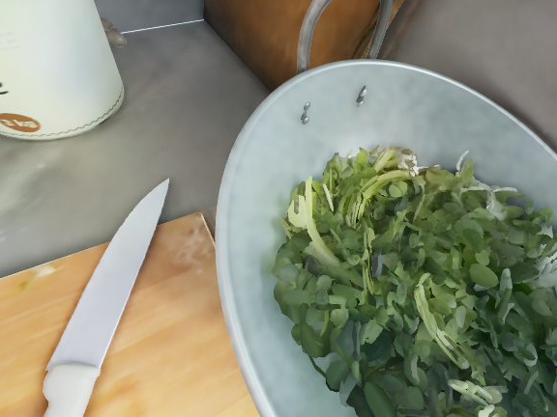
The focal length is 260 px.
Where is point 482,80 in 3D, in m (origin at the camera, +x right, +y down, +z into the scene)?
(0.220, -0.137, 0.251)

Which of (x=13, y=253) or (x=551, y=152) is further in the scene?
(x=13, y=253)

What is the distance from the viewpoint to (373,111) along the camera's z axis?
26.3 centimetres

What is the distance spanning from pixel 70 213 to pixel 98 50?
17.4cm

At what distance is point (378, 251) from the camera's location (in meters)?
0.193

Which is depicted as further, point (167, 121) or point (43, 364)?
point (167, 121)

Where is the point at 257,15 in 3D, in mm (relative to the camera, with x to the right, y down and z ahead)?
(-24, -269, 366)

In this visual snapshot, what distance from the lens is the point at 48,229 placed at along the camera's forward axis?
285 millimetres

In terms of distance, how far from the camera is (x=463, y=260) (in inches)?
8.49

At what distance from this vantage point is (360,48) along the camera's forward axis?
27.2 centimetres

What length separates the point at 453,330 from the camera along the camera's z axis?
0.192 m

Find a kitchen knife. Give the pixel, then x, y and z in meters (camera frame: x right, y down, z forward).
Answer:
[128,255], at (-0.135, 0.044, 0.257)

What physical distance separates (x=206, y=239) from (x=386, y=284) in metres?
0.183

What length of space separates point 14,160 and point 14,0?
0.166m

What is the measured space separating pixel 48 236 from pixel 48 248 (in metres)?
0.013

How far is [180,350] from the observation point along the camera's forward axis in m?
0.233

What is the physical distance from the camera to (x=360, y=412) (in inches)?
5.99

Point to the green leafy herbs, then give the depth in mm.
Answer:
[446,271], 194 mm

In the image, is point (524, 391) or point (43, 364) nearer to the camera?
point (524, 391)
